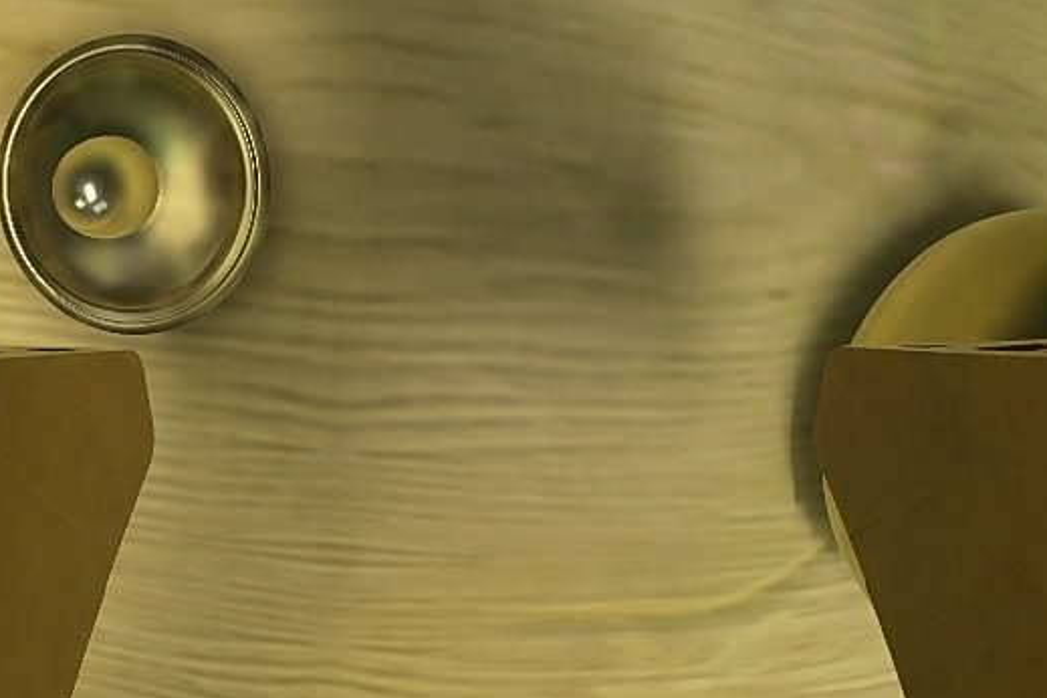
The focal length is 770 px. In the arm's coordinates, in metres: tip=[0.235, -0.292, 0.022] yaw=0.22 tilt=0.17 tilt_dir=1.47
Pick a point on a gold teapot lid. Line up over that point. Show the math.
Gold teapot lid: pixel (146, 122)
Where the gripper would land: (449, 265)
Error right in the picture ≈ -0.074 m
Error up in the picture ≈ 0.037 m
Picture right, in the arm's axes = (cos(yaw), sin(yaw)) = (cos(0.22), sin(0.22)) = (0.976, 0.218)
Picture up, in the arm's axes = (-sin(yaw), cos(yaw)) = (-0.218, 0.976)
Move = error right × picture right + error up × picture up = -0.074 × (0.976, 0.218) + 0.037 × (-0.218, 0.976) = (-0.080, 0.020) m
New position = tip + move = (0.235, -0.292) + (-0.080, 0.020) = (0.155, -0.272) m
Distance to move = √((-0.080)² + 0.020²) = 0.082 m
Already lined up (within 0.02 m)? 0.082 ≥ 0.02, so no
